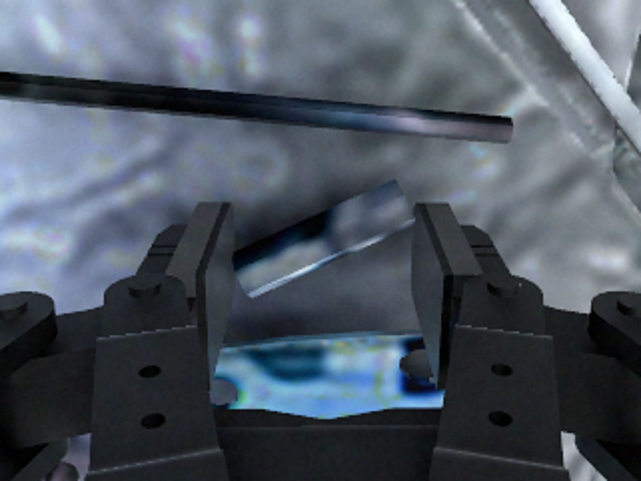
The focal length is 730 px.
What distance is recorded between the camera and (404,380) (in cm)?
16.7

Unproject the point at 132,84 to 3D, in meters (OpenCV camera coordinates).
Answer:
(-0.038, -0.032, 0.148)

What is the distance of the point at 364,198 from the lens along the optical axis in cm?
15.5

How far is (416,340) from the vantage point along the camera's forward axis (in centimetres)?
16.3

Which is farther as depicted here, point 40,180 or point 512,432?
point 40,180

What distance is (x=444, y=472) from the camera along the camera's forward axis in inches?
2.64

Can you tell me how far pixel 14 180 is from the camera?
16.0 centimetres

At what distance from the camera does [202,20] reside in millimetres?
146

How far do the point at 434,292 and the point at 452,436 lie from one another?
0.189ft

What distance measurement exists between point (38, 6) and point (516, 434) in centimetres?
12.2

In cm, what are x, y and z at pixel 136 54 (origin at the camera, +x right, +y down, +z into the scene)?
(-3.8, -3.8, 14.8)

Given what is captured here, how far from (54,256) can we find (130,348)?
0.086 meters

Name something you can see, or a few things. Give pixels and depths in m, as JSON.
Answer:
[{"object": "short shiny cylinder", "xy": [348, 232], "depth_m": 0.153}]

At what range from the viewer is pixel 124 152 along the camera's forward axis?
157mm

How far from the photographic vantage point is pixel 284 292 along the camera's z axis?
0.561 ft

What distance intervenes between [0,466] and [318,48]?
9.2 cm

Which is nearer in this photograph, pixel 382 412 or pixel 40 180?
pixel 382 412
